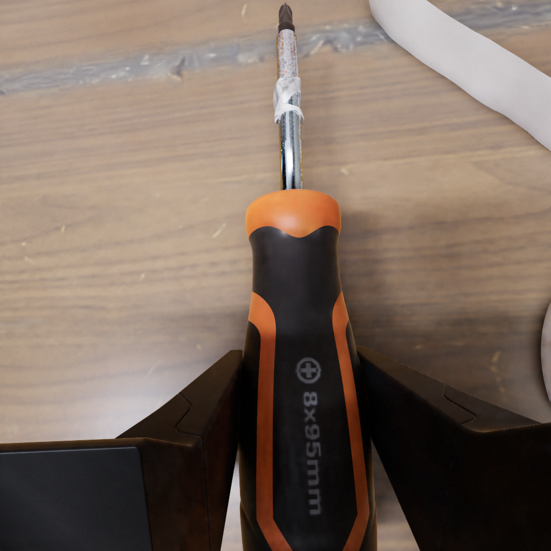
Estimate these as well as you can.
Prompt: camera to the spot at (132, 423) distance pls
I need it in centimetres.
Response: 14.4 centimetres

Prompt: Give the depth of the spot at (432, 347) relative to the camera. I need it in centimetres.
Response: 13.6 centimetres

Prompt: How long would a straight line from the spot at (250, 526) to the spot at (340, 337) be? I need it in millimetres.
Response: 51 millimetres

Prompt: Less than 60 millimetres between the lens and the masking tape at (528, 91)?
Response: no

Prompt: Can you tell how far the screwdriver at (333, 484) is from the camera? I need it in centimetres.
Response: 7.6 centimetres

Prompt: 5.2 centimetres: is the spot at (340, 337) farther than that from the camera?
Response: yes

